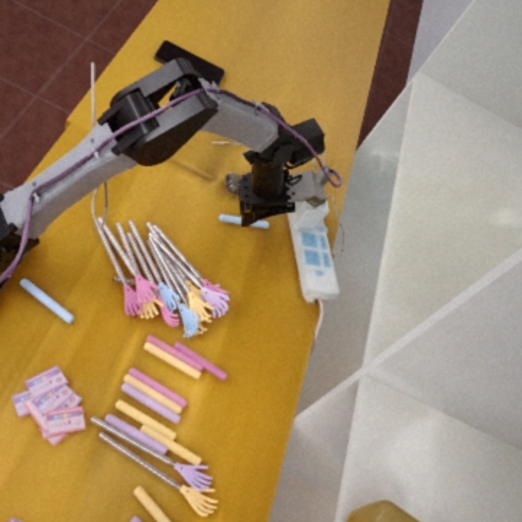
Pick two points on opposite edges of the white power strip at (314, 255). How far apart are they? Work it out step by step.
Physical size ≈ 7.3 cm
Edge pixels: (296, 259), (330, 252)
Size in the image = √((330 - 296)² + (259 - 252)²) = 35 px
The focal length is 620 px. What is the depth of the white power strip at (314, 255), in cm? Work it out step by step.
Distance = focal length × physical size / size in the image = 620 × 7.3 / 35 = 129.3 cm
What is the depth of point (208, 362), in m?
1.023
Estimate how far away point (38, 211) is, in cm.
83.7
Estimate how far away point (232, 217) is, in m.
1.212
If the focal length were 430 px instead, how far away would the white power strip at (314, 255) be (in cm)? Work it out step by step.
Distance = focal length × physical size / size in the image = 430 × 7.3 / 35 = 89.7 cm
